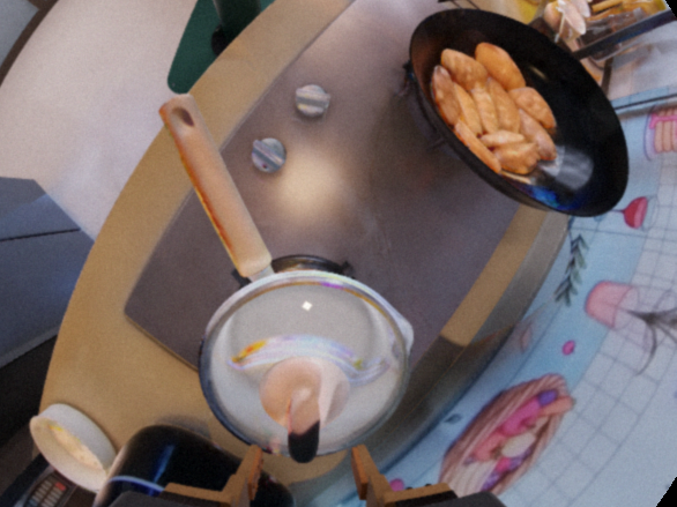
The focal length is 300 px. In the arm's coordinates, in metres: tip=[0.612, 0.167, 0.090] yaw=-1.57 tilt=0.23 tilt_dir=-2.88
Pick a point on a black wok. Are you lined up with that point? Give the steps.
Black wok: at (567, 180)
Where the gripper would land: (304, 414)
Gap right in the image ≈ 0.325 m
Gap up in the image ≈ 0.184 m
Image right, in the arm's axes = (cos(yaw), sin(yaw)) = (cos(-1.57), sin(-1.57)) = (0.001, -1.000)
Image up, in the arm's axes = (-sin(yaw), cos(yaw)) = (1.000, 0.001)
Move = gap right · image right + gap up · image up = 0.325 · (0.001, -1.000) + 0.184 · (1.000, 0.001) = (0.184, -0.325) m
Goal = tip + move = (0.612, 0.167) + (0.184, -0.325) = (0.796, -0.158) m
Distance to move = √(0.184² + (-0.325)²) = 0.373 m
Lined up (within 0.02 m)? 0.373 ≥ 0.02, so no
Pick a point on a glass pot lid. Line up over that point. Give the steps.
Glass pot lid: at (273, 370)
Where the gripper would land: (304, 414)
Gap right in the image ≈ -0.022 m
Gap up in the image ≈ 0.010 m
Image right, in the arm's axes = (cos(yaw), sin(yaw)) = (cos(-1.57), sin(-1.57)) = (0.001, -1.000)
Image up, in the arm's axes = (-sin(yaw), cos(yaw)) = (1.000, 0.001)
Move = gap right · image right + gap up · image up = -0.022 · (0.001, -1.000) + 0.010 · (1.000, 0.001) = (0.010, 0.022) m
Goal = tip + move = (0.612, 0.167) + (0.010, 0.022) = (0.622, 0.189) m
Distance to move = √(0.010² + 0.022²) = 0.024 m
Lined up already (within 0.02 m)? 0.024 ≥ 0.02, so no
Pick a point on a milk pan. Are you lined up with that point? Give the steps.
Milk pan: at (237, 233)
Where the gripper would land: (304, 414)
Gap right in the image ≈ -0.048 m
Gap up in the image ≈ 0.116 m
Image right, in the arm's axes = (cos(yaw), sin(yaw)) = (cos(-1.57), sin(-1.57)) = (0.001, -1.000)
Image up, in the arm's axes = (-sin(yaw), cos(yaw)) = (1.000, 0.001)
Move = gap right · image right + gap up · image up = -0.048 · (0.001, -1.000) + 0.116 · (1.000, 0.001) = (0.116, 0.048) m
Goal = tip + move = (0.612, 0.167) + (0.116, 0.048) = (0.728, 0.215) m
Distance to move = √(0.116² + 0.048²) = 0.126 m
Lined up (within 0.02 m)? 0.126 ≥ 0.02, so no
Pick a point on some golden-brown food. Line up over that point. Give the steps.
Golden-brown food: at (473, 74)
Where the gripper would land: (304, 414)
Gap right in the image ≈ 0.226 m
Gap up in the image ≈ 0.322 m
Image right, in the arm's axes = (cos(yaw), sin(yaw)) = (cos(-1.57), sin(-1.57)) = (0.001, -1.000)
Image up, in the arm's axes = (-sin(yaw), cos(yaw)) = (1.000, 0.001)
Move = gap right · image right + gap up · image up = 0.226 · (0.001, -1.000) + 0.322 · (1.000, 0.001) = (0.322, -0.226) m
Goal = tip + move = (0.612, 0.167) + (0.322, -0.226) = (0.934, -0.059) m
Distance to move = √(0.322² + (-0.226)²) = 0.393 m
Lined up already (within 0.02 m)? 0.393 ≥ 0.02, so no
